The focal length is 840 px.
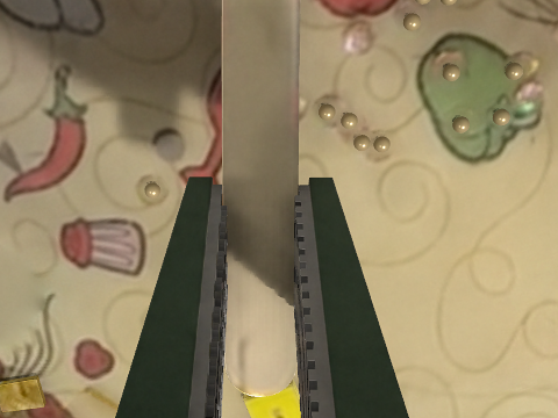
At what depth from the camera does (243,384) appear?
0.167 m

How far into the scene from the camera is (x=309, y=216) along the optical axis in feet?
0.503

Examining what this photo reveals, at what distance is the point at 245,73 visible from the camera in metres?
0.158

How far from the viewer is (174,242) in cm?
14.3

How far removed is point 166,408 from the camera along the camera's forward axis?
108mm

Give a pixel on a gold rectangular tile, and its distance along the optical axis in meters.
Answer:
[23, 387], 0.246 meters

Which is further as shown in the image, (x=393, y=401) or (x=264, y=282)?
(x=264, y=282)

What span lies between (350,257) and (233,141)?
0.117ft

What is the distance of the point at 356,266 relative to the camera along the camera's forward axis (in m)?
0.137

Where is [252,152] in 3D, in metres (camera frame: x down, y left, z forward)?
(-0.011, 0.005, 0.160)

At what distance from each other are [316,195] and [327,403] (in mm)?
56

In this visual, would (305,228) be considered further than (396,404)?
Yes

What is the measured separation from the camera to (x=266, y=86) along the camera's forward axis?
0.158 meters

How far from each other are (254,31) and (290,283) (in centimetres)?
4.9

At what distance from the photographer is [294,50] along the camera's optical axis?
0.158 meters

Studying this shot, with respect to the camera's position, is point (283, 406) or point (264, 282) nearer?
point (264, 282)

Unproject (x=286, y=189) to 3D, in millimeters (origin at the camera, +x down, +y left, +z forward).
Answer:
(-4, -1, 162)

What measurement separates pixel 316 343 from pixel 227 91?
2.28 inches
